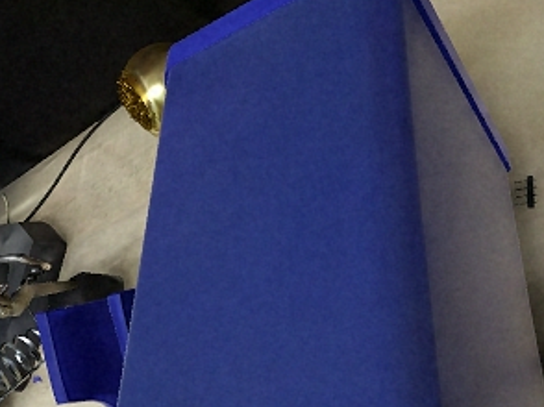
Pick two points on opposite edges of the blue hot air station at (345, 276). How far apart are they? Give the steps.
Actual size ≈ 18.6 cm
Endpoints: (101, 404), (510, 191)
Size in the image = sqrt((510 - 101)^2 + (404 - 191)^2) = 461 px
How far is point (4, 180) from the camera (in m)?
0.55
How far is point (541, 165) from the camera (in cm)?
25.4
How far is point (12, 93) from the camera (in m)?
0.46
